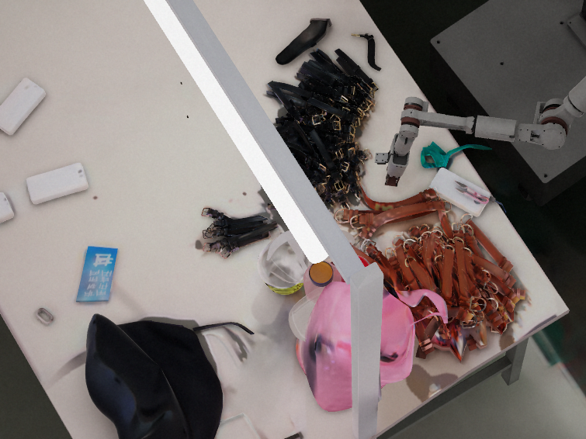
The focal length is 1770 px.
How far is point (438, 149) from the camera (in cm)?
465.3
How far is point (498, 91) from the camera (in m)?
5.116
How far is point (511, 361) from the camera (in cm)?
502.8
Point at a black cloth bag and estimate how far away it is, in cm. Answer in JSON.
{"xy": [152, 381], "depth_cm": 438.4}
